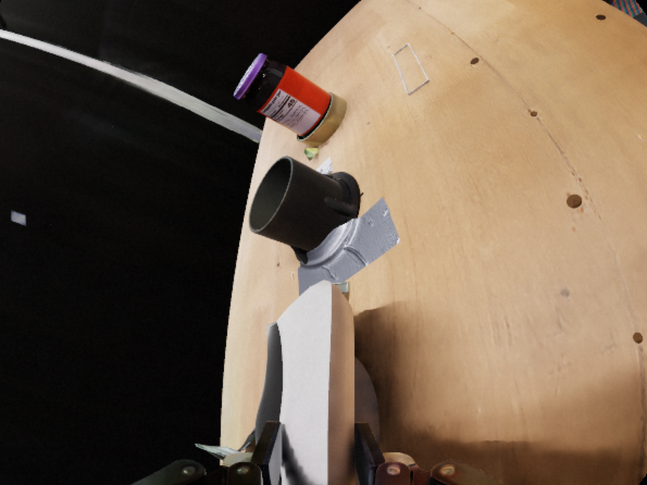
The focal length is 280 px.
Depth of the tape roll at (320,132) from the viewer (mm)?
I'd say 327 mm.

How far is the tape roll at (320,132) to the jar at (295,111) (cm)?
About 4.2 cm apart.

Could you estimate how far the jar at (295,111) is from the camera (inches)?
Close to 12.0 in.

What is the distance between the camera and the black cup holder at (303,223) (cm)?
It's roughly 23.6 cm from the lens.

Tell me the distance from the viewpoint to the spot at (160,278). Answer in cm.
Around 53.4 cm.

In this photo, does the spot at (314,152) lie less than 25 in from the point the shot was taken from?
yes

